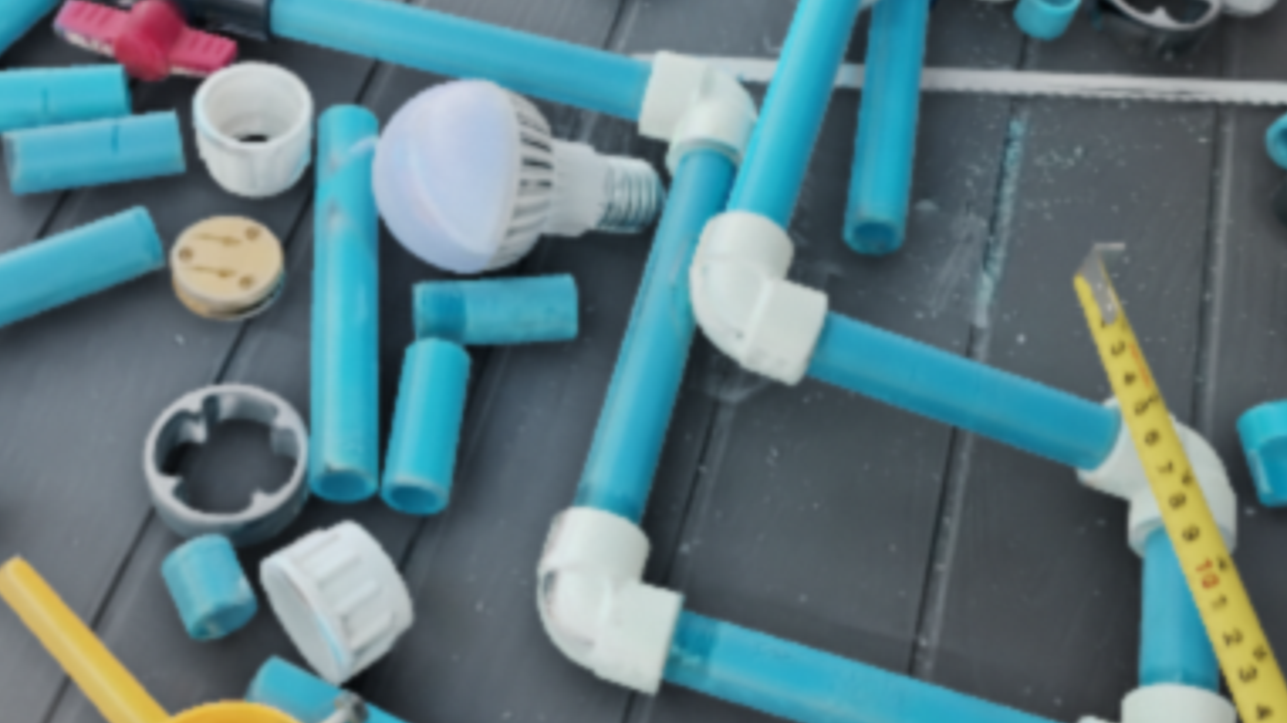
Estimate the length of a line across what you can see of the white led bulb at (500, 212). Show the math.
True size: about 5.5 cm
Edges: (468, 273), (547, 124)
Apparent size = sqrt((547 - 468)^2 + (273 - 124)^2) = 169 px
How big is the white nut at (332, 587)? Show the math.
True size: about 3.9 cm
Edges: (301, 539), (378, 655)
Apparent size = sqrt((378 - 301)^2 + (655 - 539)^2) = 139 px
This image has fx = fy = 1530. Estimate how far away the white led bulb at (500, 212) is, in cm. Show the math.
Depth = focal length * true size / apparent size = 1530 * 5.5 / 169 = 49.8 cm
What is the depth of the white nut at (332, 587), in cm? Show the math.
Depth = focal length * true size / apparent size = 1530 * 3.9 / 139 = 42.9 cm
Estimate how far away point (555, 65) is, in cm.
54.4
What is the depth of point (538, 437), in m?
0.498
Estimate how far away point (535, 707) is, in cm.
45.0
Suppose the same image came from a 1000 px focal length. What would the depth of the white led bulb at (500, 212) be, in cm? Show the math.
Depth = focal length * true size / apparent size = 1000 * 5.5 / 169 = 32.5 cm
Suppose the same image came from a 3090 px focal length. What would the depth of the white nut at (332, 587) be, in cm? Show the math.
Depth = focal length * true size / apparent size = 3090 * 3.9 / 139 = 86.7 cm
